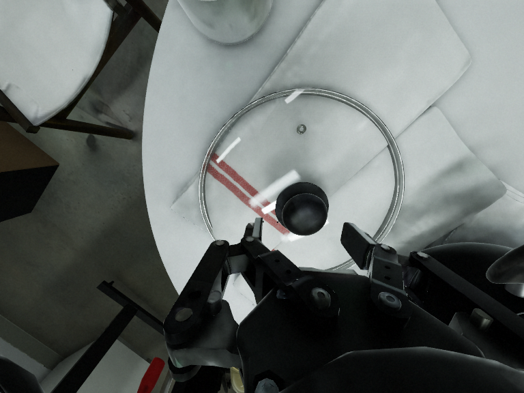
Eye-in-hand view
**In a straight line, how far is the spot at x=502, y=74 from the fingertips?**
About 0.257m.

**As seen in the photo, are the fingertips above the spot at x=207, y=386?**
Yes.

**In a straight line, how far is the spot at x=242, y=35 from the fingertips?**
About 0.188m.

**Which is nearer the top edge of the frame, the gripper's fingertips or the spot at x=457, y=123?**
The spot at x=457, y=123.

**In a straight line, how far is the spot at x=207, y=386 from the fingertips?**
About 0.417m.

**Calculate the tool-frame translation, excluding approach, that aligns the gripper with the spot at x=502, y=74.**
Right by 0.205m / up by 0.141m.

